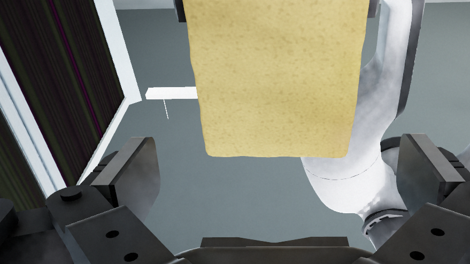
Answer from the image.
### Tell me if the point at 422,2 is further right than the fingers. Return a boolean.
true

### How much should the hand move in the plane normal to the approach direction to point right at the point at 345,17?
right: 2.3 centimeters, up: 4.7 centimeters

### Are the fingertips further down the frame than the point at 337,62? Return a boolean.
true

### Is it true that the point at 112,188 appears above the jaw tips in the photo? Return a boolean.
false

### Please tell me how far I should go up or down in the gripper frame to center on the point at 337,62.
up: 3.0 centimeters

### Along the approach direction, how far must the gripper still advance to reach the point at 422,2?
28.2 centimeters

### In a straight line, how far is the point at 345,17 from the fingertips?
5.3 centimeters

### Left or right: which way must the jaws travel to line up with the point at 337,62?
right

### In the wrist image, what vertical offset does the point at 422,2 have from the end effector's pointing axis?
up: 2.9 centimeters

